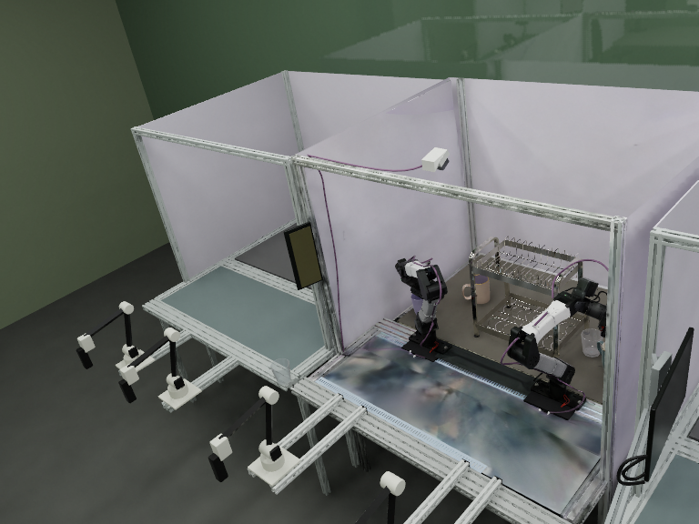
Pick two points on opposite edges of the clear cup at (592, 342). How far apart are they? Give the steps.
Actual size ≈ 11.5 cm
Opposite edges: (591, 328), (594, 357)
Size in pixels = √((594 − 591)² + (357 − 328)²) = 29 px
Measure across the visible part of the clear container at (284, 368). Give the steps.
Actual size ≈ 11.2 cm
Opposite edges: (279, 358), (281, 384)
Size in pixels = √((281 − 279)² + (384 − 358)²) = 26 px
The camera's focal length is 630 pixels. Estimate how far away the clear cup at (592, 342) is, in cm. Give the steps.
Distance from the camera = focal length × actual size / size in pixels = 630 × 11.5 / 29 = 249.8 cm
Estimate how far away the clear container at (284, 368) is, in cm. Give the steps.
Distance from the camera = focal length × actual size / size in pixels = 630 × 11.2 / 26 = 271.4 cm
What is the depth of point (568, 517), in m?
1.933
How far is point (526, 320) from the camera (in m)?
2.813
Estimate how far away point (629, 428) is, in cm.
203.6
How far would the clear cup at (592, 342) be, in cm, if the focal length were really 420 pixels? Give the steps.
Distance from the camera = focal length × actual size / size in pixels = 420 × 11.5 / 29 = 166.6 cm
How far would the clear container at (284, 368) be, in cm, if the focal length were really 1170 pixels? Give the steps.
Distance from the camera = focal length × actual size / size in pixels = 1170 × 11.2 / 26 = 504.0 cm
